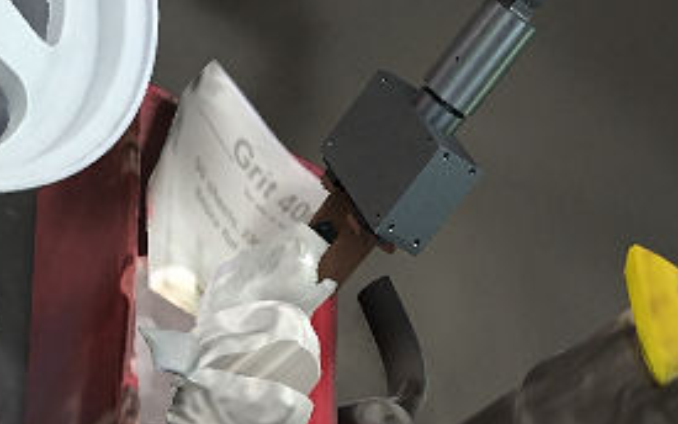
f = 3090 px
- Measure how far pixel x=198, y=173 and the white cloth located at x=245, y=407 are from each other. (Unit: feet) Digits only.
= 1
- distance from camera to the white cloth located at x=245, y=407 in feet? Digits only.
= 8
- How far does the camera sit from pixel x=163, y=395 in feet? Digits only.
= 8
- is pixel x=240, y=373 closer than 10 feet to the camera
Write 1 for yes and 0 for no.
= 1
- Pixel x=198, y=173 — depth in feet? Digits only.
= 8
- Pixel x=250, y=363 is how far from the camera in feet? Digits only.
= 8
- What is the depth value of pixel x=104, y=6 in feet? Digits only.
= 7
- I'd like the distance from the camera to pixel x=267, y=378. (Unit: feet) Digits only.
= 8
